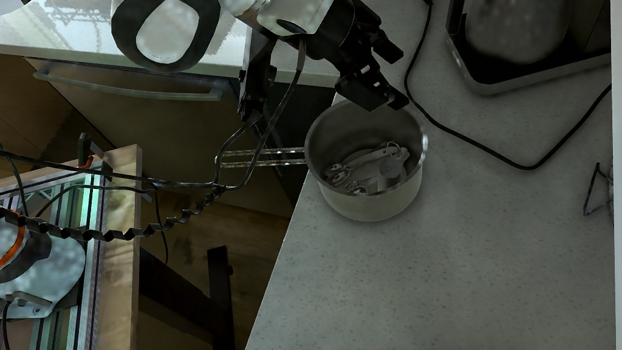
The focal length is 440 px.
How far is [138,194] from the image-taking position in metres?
1.021

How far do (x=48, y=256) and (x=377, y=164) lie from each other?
0.616m

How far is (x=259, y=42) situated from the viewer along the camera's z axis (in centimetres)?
48.4

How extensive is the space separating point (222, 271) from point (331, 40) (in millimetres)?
1301

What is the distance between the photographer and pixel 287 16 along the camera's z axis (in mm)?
390

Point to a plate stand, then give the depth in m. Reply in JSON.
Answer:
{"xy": [597, 169], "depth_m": 0.608}

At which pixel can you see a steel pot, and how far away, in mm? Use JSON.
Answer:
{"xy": [347, 125], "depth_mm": 708}

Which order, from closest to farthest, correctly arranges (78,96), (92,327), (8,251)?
1. (8,251)
2. (92,327)
3. (78,96)

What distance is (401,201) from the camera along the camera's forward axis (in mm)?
627

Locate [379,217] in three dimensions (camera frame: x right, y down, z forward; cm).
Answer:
(10.1, 6.3, 64.5)

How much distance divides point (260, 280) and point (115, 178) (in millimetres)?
756

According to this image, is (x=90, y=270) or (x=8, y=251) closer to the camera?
(x=8, y=251)

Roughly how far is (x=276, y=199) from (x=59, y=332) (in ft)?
2.488

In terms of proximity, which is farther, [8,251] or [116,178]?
[116,178]

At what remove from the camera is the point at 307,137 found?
2.113 feet

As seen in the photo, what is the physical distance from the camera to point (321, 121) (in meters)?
0.663

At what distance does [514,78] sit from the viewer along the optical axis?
0.713 m

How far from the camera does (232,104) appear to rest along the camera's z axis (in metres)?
1.040

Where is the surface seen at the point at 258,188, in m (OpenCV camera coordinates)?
(-0.173, 0.045, 1.446)

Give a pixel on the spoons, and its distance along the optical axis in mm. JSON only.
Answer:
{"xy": [336, 173], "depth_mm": 706}

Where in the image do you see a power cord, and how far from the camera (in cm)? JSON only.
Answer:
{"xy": [542, 162], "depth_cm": 65.9}
